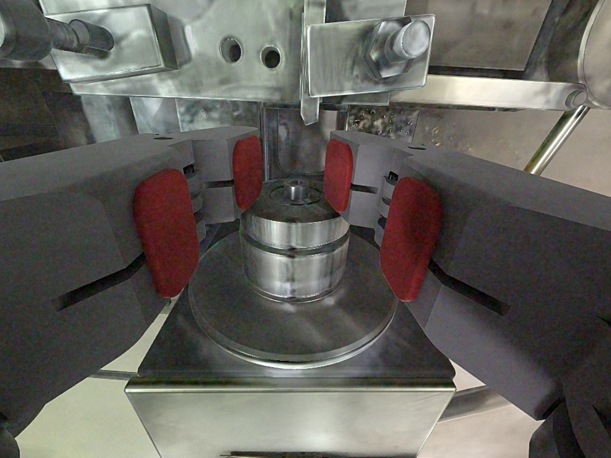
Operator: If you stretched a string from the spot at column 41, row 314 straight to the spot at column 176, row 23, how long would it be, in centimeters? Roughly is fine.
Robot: About 15 centimeters.
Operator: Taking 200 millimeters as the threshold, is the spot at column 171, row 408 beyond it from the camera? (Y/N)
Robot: N
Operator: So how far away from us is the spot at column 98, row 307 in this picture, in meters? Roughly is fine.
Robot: It's roughly 0.05 meters from the lens.
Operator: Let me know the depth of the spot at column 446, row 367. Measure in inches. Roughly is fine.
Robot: Somewhere near 5 inches.
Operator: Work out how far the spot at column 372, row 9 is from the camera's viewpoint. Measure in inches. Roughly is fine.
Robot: Close to 5 inches.
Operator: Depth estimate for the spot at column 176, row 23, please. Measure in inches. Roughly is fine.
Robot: Approximately 5 inches.
